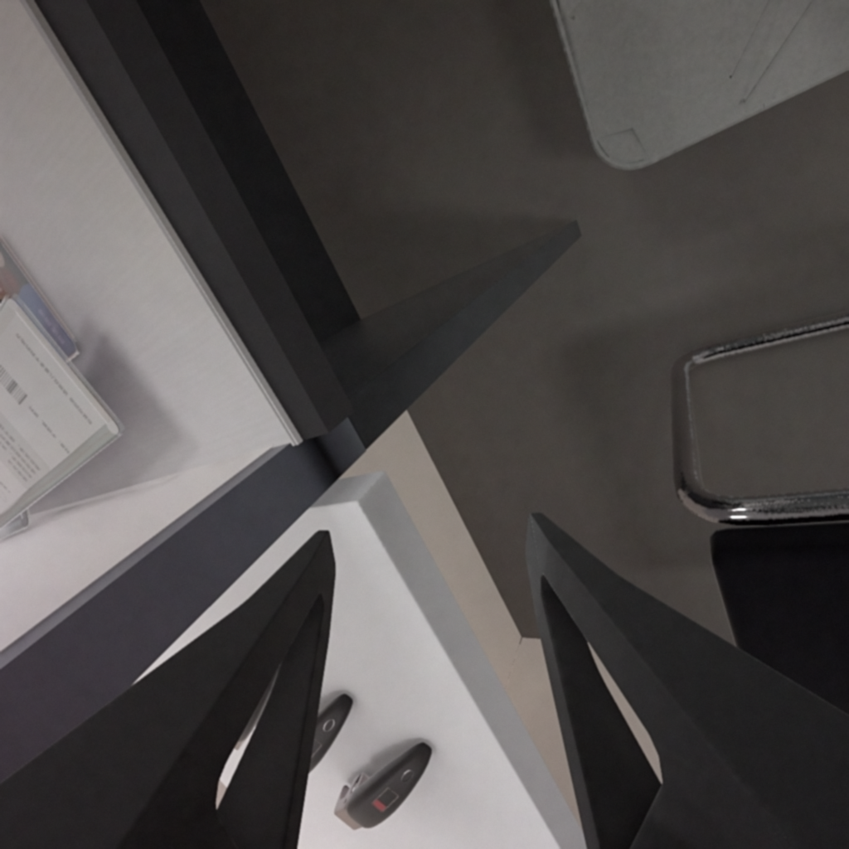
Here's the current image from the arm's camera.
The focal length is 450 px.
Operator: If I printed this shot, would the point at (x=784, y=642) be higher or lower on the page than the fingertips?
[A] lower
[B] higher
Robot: A
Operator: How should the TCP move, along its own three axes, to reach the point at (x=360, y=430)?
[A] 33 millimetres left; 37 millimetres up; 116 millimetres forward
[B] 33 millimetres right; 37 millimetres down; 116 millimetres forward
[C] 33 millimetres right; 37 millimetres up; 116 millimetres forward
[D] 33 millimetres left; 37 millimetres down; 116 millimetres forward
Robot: D
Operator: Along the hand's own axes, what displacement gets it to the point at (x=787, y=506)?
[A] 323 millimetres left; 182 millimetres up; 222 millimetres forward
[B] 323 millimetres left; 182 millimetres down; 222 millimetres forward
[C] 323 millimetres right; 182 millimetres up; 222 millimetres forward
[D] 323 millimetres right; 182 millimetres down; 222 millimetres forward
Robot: D
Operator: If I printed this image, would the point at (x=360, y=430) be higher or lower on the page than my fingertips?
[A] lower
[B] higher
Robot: B
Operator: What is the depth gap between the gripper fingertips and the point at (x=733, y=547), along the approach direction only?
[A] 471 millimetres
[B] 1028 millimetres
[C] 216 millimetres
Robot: C
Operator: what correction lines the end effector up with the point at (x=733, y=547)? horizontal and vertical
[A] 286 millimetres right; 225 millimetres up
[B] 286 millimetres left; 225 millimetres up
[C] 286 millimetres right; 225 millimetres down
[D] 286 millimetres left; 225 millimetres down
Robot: C
